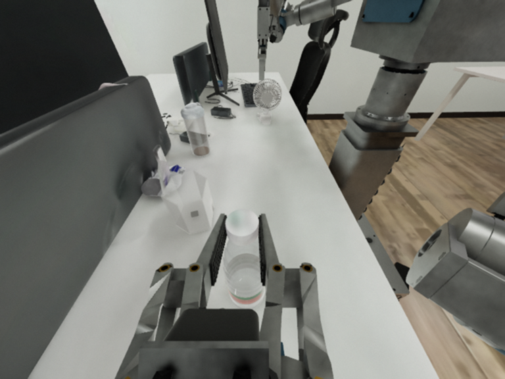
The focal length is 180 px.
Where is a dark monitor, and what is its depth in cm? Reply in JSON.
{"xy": [214, 33], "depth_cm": 73.9}
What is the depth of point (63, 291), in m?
0.305
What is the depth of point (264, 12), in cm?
59.3
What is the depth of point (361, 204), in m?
0.679
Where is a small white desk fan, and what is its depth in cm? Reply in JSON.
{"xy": [266, 99], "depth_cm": 82.4}
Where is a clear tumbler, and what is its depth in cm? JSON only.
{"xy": [200, 131], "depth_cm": 61.6}
